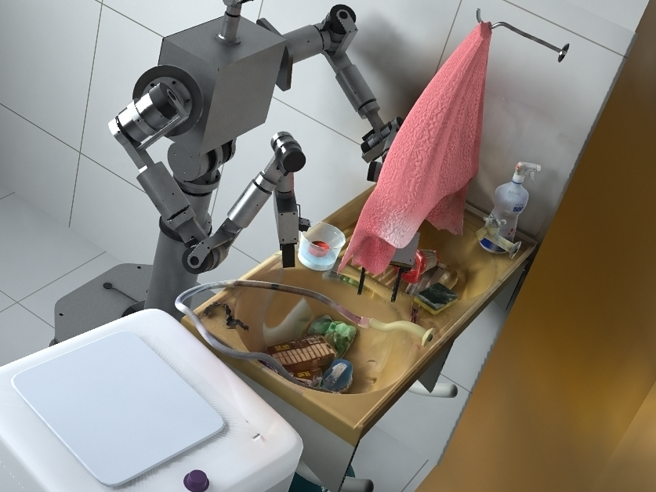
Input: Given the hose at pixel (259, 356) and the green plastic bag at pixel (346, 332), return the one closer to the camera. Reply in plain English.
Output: Pretty sure it's the hose.
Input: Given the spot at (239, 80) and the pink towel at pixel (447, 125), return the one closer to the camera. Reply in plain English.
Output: Pretty sure it's the pink towel at pixel (447, 125).
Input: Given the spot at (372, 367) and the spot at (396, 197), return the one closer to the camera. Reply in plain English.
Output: Pretty sure it's the spot at (396, 197).
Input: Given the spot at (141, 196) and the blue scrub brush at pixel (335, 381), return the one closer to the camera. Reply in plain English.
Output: Pretty sure it's the blue scrub brush at pixel (335, 381).
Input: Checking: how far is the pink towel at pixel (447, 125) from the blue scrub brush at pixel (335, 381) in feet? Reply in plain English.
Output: Estimated: 2.3 ft.
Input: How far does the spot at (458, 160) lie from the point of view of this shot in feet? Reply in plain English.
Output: Around 7.6 ft.
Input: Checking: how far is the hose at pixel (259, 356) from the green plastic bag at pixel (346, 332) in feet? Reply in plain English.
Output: That's roughly 1.3 ft.
